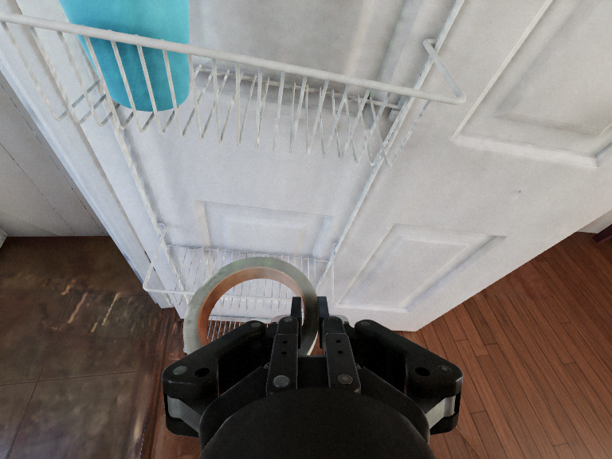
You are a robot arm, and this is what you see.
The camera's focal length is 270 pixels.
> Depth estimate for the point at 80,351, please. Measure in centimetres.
Maybe 75.0cm.
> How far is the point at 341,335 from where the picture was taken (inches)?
That's 5.5in.
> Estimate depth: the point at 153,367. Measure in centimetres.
Its depth is about 76.1cm.
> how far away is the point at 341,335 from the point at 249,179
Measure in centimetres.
Roughly 29.1cm.
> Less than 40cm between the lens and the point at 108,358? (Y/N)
N
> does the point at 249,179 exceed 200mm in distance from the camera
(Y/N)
Y
